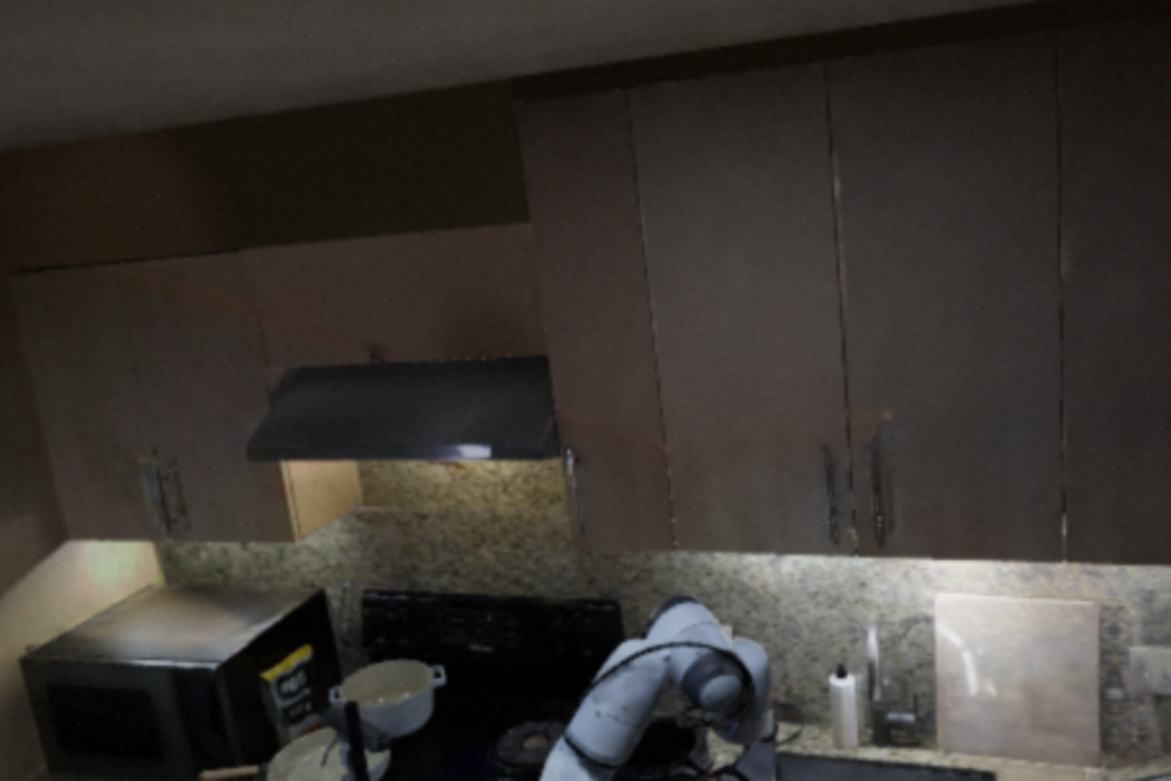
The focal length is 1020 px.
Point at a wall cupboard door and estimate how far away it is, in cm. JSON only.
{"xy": [1151, 294], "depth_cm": 182.4}
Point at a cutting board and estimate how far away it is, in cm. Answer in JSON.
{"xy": [1025, 651], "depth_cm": 232.5}
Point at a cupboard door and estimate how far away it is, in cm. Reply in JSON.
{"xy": [209, 376], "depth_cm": 257.5}
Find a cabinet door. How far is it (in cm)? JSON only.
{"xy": [607, 345], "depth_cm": 220.5}
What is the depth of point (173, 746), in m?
2.597
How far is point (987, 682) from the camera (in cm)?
236.5
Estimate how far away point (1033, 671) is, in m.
2.323
